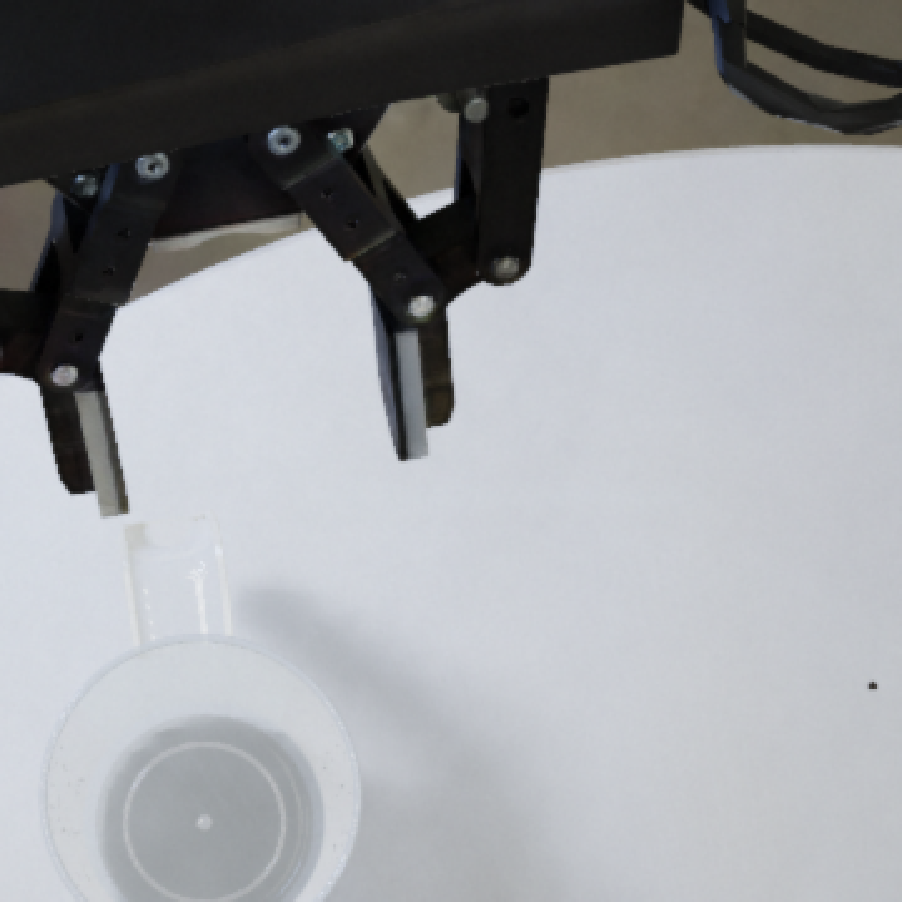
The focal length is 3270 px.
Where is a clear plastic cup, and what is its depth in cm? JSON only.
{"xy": [191, 720], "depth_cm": 92.9}
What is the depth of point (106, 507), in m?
0.699
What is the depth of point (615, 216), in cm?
95.8
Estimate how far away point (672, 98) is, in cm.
172.4
